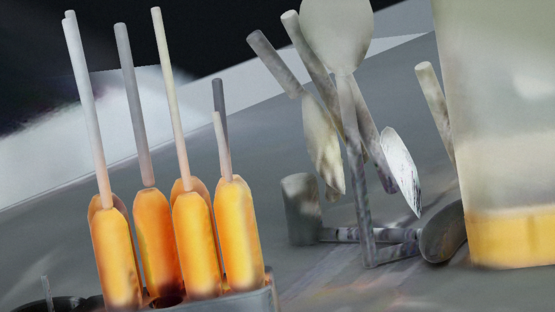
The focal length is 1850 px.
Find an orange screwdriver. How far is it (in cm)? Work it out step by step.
Location: (193, 252)
Endpoints: (177, 249), (214, 243)
Apparent size = sqrt((214 - 177)^2 + (249 - 243)^2) = 37 px
Real size ≈ 1.2 cm
Distance from the camera = focal length * real size / apparent size = 1850 * 1.2 / 37 = 60.0 cm
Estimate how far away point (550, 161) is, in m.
0.692
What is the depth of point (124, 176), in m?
0.972
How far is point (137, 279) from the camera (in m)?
0.605
